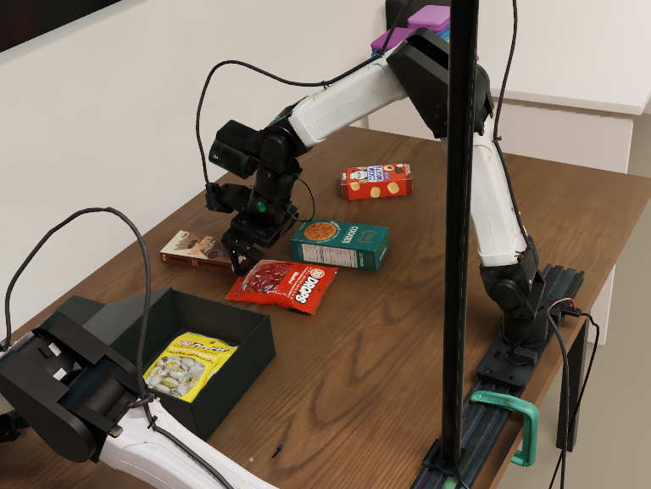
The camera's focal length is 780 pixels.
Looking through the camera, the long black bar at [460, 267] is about seventy-seven centimetres away.
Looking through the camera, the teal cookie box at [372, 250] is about one hundred thirty-two centimetres away.
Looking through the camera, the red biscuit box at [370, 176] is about one hundred fifty-five centimetres away.
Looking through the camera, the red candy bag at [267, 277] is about one hundred thirty-one centimetres away.
